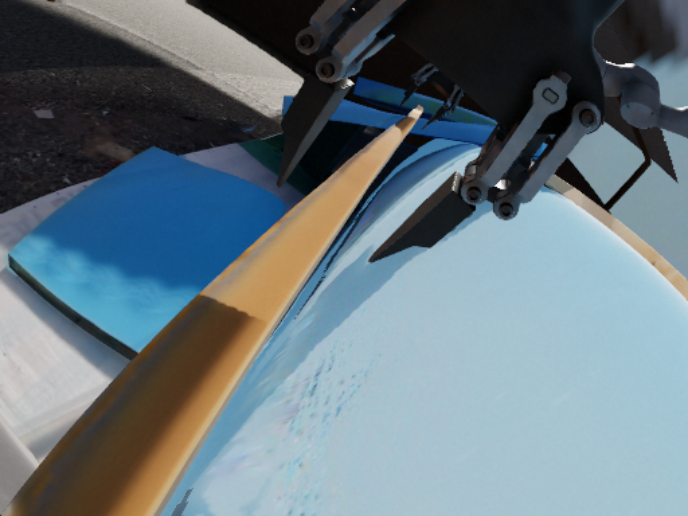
Camera-to-point <579, 274> range, in millimeters? Digits only.
196
Which one is more in the foreground, the wooden plank seen at <229, 324> or point <598, 419>?
wooden plank seen at <229, 324>
Give the depth of point <457, 496> relative to the camera. (Unit: millimeters) Digits only.
112
What's the distance from my viewpoint to point <282, 293>, in millimeters? Digits only.
97
I'd like the distance from the camera to point <70, 393>. (Unit: millimeters) Digits only.
341
Is point <554, 18> nearer to the point the photo was taken from than point <46, 413>?
yes
I need the actual distance from point <70, 393> to the wooden plank seen at <229, 324>, not the on-screen one. (Unit: millimeters) Digits only.
463
